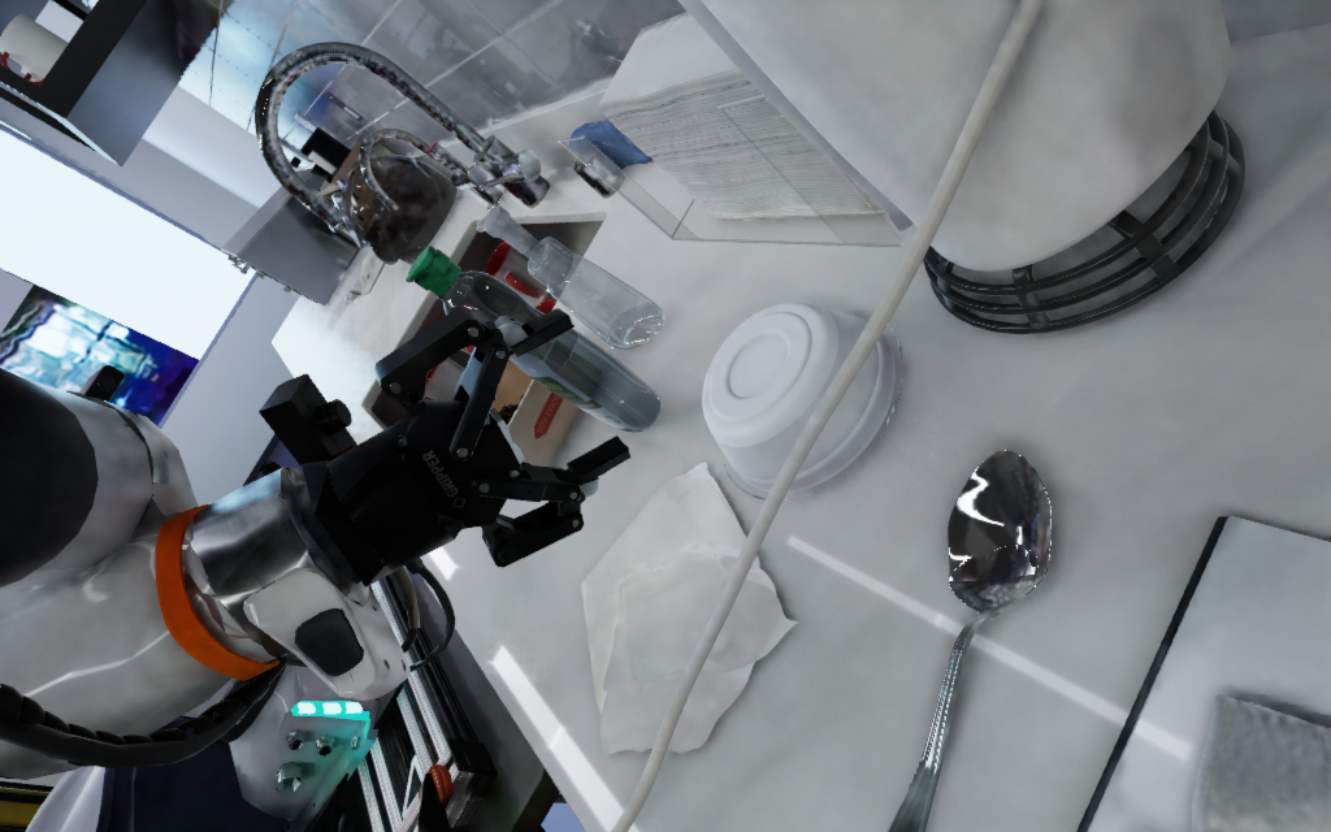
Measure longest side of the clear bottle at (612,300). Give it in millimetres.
around 102 mm

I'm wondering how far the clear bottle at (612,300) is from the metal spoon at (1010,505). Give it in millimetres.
around 393 mm

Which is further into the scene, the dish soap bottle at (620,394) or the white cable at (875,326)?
the dish soap bottle

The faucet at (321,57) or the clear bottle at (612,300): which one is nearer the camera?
the clear bottle

